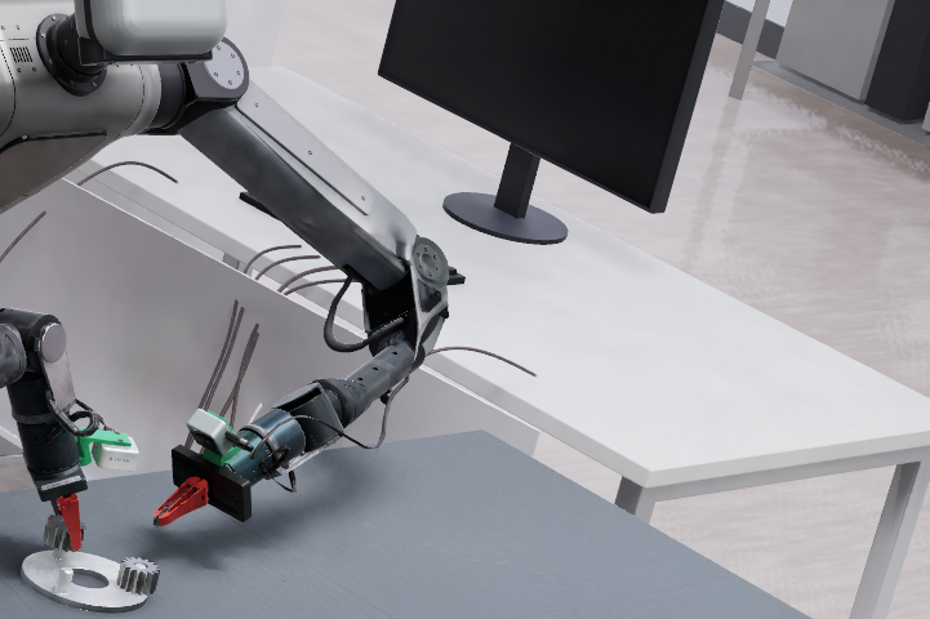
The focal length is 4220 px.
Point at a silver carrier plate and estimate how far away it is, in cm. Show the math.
Pixel: (50, 577)
Opposite edges: (22, 566), (148, 597)
Apparent span = sqrt((148 - 22)^2 + (597 - 566)^2) = 130 px
Real span ≈ 13.7 cm
Depth = focal length * real span / apparent span = 4220 * 13.7 / 130 = 444.7 cm
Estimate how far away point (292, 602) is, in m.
4.554
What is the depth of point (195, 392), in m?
5.915
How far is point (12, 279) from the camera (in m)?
6.146
